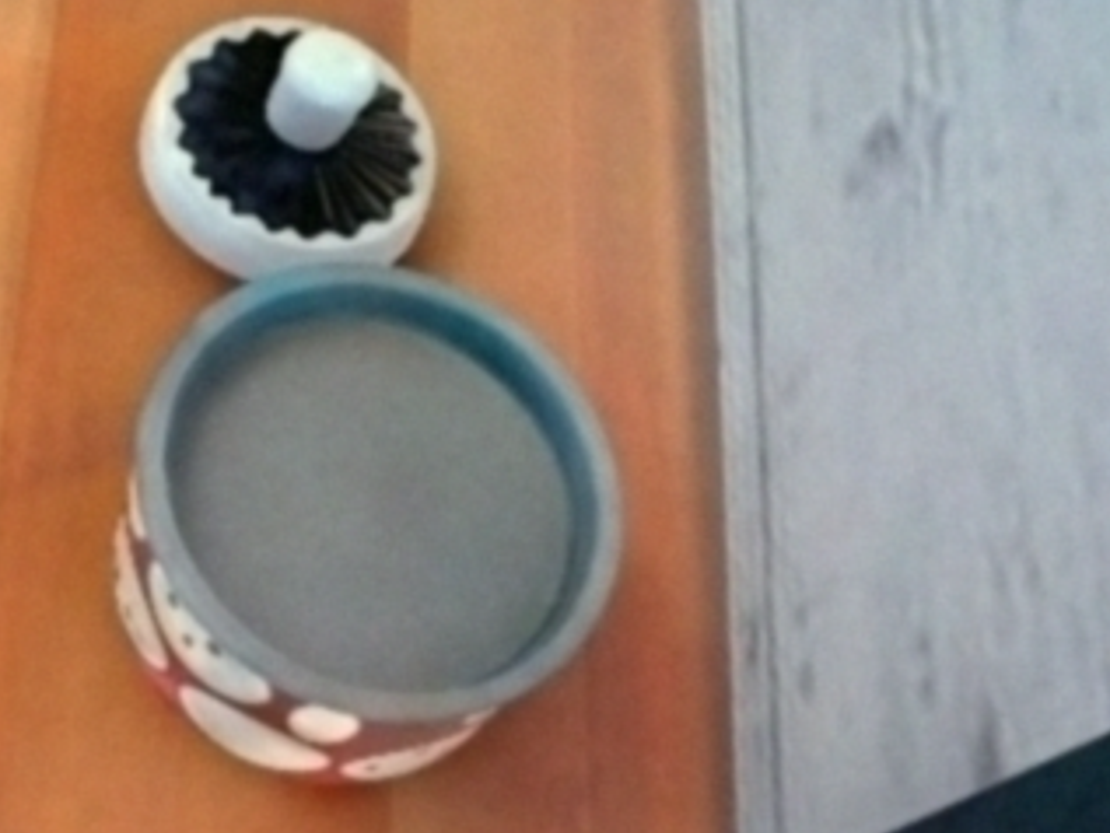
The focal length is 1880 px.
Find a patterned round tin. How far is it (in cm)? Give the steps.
Location: (439, 460)
Edges: (140, 671), (556, 359)
Apparent span = √((556 - 140)² + (671 - 359)²) = 520 px
Real span ≈ 7.0 cm
Distance from the camera = focal length × real span / apparent span = 1880 × 7.0 / 520 = 25.3 cm
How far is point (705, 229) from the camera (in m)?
0.319
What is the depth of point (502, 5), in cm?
32.8
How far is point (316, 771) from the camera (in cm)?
25.3
